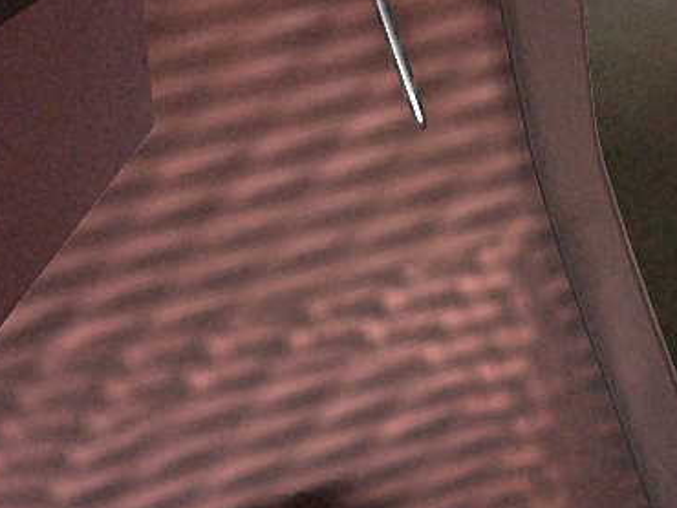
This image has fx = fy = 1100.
How far away does the point at 352,280 sit from the point where this was shot? Answer: 17.5 centimetres.
Depth estimate for the point at 562,84, please. Answer: 16.7 centimetres.
How far is the point at 346,110 from the point at 443,154? Answer: 1.7 centimetres.
In this picture, how far from the camera is the point at 443,154? Answer: 17.0 centimetres.
What's the z-distance of the point at 346,110 from the camera? Answer: 16.6 centimetres.
Tell me the distance from the viewpoint to the point at 496,68. Answer: 16.6 centimetres.
Camera distance of the point at 74,362? Answer: 17.5 centimetres.
Looking at this photo, what's the depth of the point at 573,393? Answer: 18.6 centimetres.
